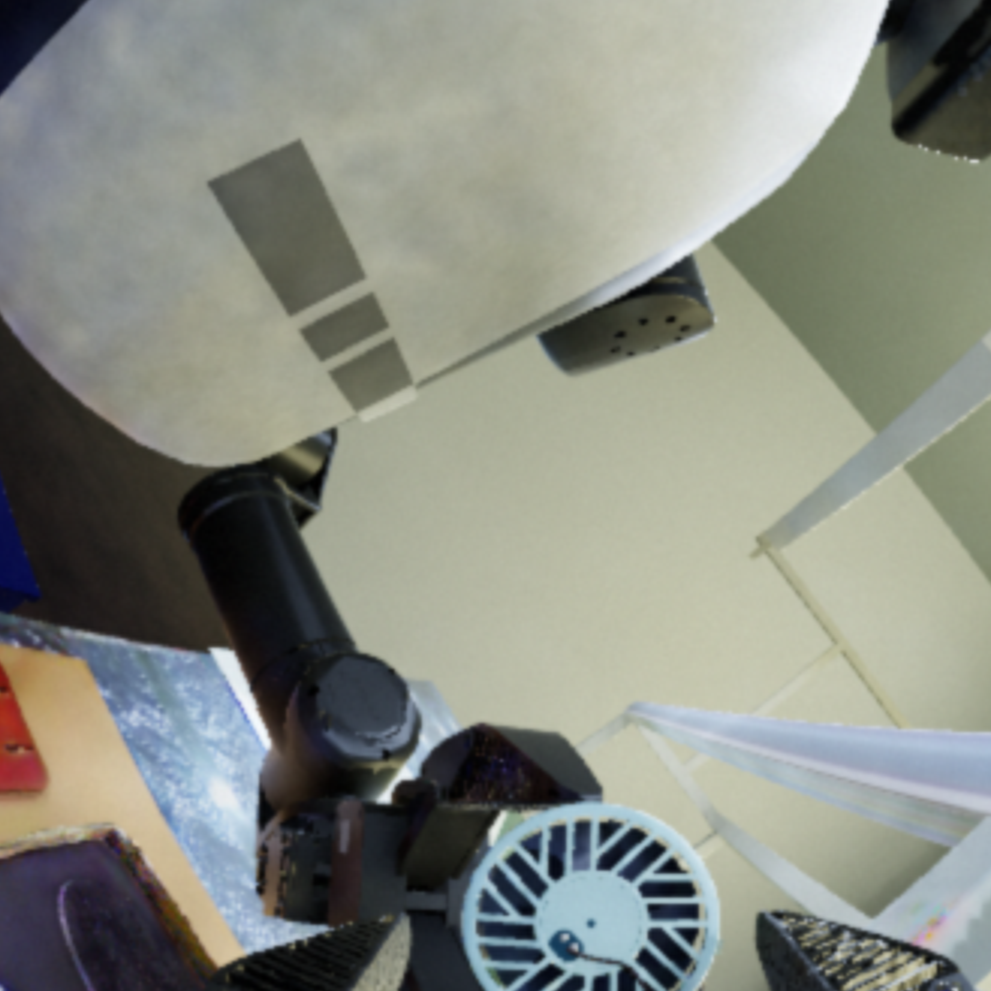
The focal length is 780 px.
Give the vertical distance between the gripper's pointing direction and the shallow tray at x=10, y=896 in the hand-mounted camera view. Answer: 11.0 centimeters down
What vertical jog, in the gripper's own frame, puts the fingertips in line with the point at x=453, y=266? Answer: 17.0 centimeters up
Determine if the shallow tray is positioned left of the end effector. Reply YES or NO. Answer: YES
